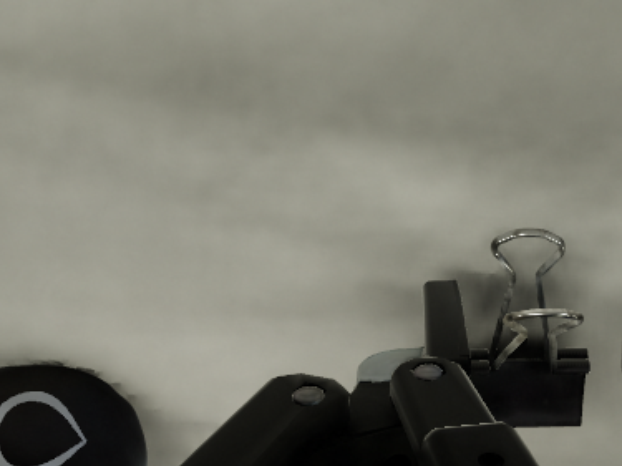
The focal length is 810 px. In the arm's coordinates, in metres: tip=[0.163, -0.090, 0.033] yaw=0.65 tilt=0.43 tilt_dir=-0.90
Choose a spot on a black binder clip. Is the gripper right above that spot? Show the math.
Black binder clip: at (539, 395)
Where the gripper would land: (533, 274)
Error right in the image ≈ 0.004 m
Error up in the image ≈ -0.031 m
Image right, in the arm's axes = (cos(yaw), sin(yaw)) = (cos(0.65), sin(0.65)) = (0.796, 0.605)
Image up, in the arm's axes = (-sin(yaw), cos(yaw)) = (-0.605, 0.796)
Move = error right × image right + error up × image up = 0.004 × (0.796, 0.605) + (-0.031) × (-0.605, 0.796) = (0.022, -0.022) m
Target = tip + move = (0.163, -0.090) + (0.022, -0.022) = (0.185, -0.112) m
Length of the move = √(0.022² + (-0.022)²) = 0.031 m
Lined up (within 0.02 m)? 0.031 ≥ 0.02, so no
